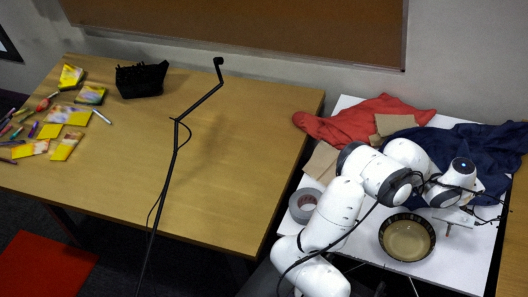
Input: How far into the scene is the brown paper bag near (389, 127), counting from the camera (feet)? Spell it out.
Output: eight feet
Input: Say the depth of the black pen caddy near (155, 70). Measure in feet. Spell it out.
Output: nine feet
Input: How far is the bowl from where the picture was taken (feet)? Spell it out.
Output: seven feet
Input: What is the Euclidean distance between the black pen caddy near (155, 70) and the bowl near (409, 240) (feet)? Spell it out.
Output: five feet
